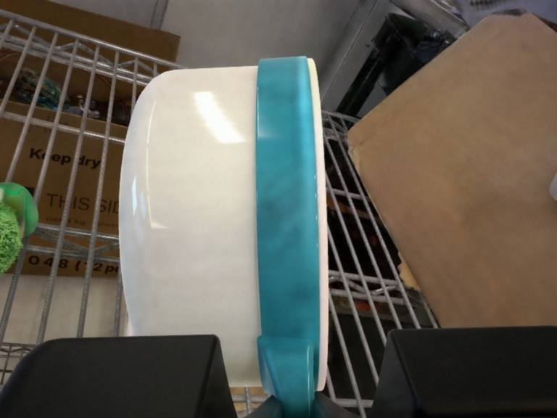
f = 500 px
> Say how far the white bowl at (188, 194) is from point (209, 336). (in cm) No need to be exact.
9 centimeters
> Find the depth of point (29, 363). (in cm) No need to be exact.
5 centimeters
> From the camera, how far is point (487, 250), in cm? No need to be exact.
41 centimeters
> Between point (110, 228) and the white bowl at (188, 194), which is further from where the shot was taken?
point (110, 228)
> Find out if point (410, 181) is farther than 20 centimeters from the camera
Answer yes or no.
yes
